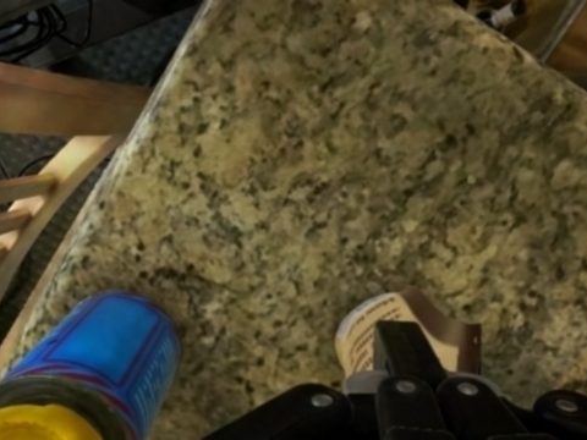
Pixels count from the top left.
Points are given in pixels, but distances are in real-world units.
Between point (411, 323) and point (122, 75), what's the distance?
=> Around 123.2 cm, point to point.
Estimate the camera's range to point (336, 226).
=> It's 34.9 cm away.
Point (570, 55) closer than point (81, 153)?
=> no
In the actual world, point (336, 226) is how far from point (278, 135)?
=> approx 6.4 cm
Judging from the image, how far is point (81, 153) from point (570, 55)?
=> My estimate is 108.3 cm.
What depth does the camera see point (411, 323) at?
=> Looks like 16.3 cm.
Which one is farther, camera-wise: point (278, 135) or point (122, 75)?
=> Point (122, 75) is more distant.
